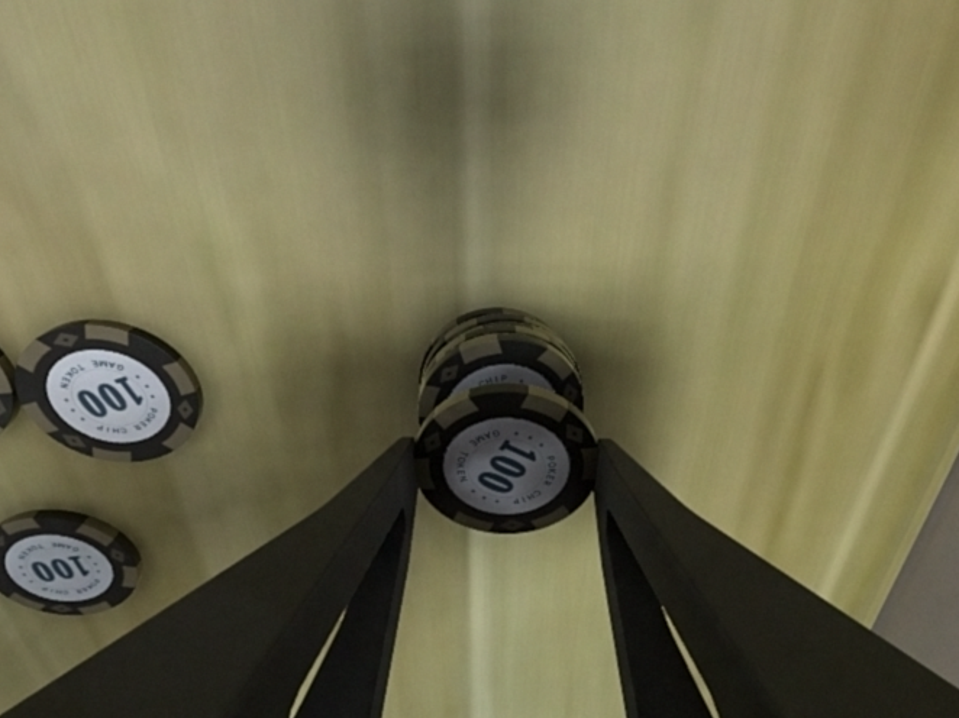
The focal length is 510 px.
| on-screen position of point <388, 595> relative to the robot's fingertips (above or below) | below |
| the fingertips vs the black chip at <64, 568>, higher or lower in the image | higher |
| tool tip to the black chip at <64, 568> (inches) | 5.4 |
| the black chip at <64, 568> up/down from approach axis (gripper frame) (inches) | down 2.0 |
